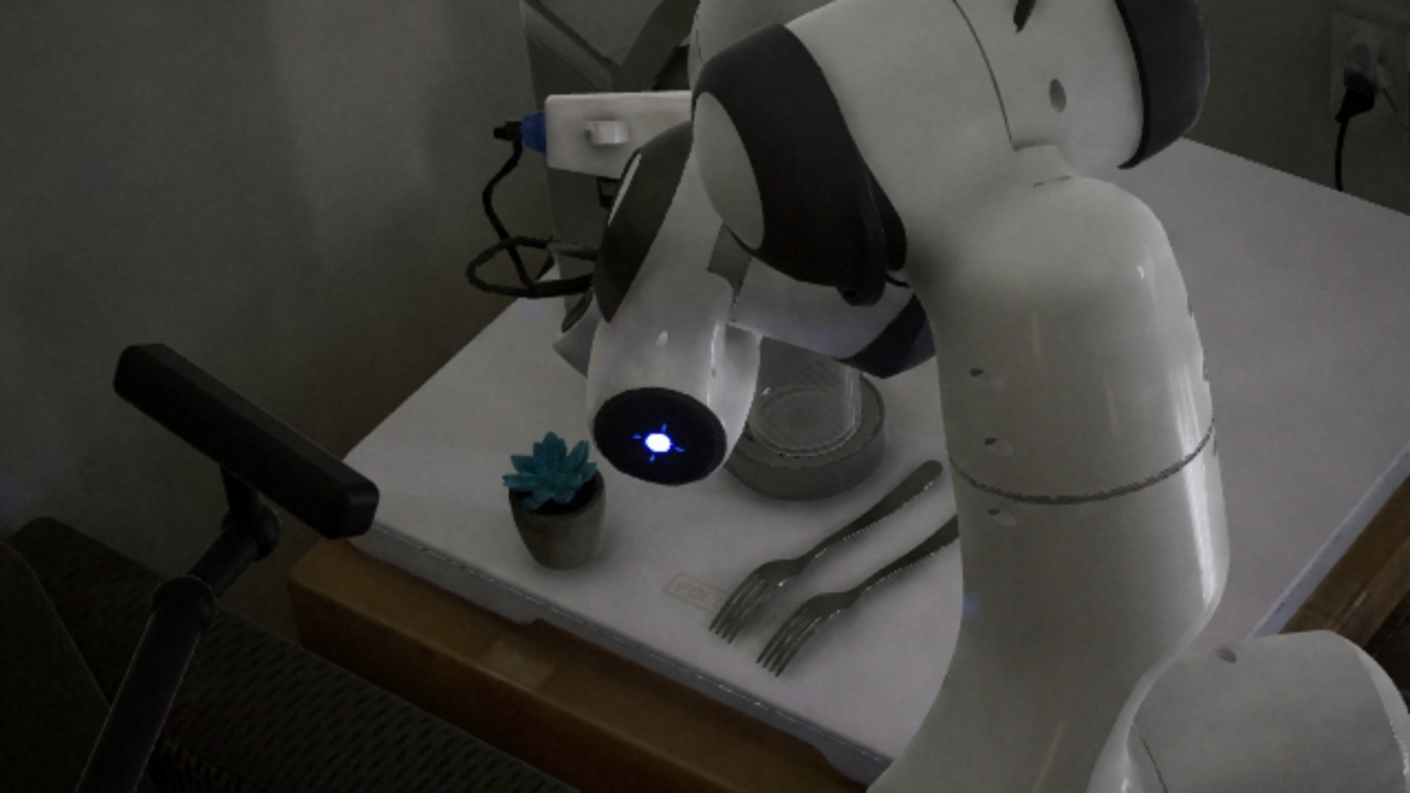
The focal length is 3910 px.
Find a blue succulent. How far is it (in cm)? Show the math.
Position in the image: (567, 494)
Edge pixels: (536, 443), (584, 563)
Size in pixels = √((584 − 536)² + (563 − 443)²) = 129 px
Real size ≈ 8.4 cm
Depth = focal length × real size / size in pixels = 3910 × 8.4 / 129 = 254.6 cm
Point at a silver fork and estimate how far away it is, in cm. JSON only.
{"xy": [941, 536], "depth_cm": 248.5}
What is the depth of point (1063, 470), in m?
1.557
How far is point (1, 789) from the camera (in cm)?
239.5
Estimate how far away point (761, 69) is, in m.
1.563
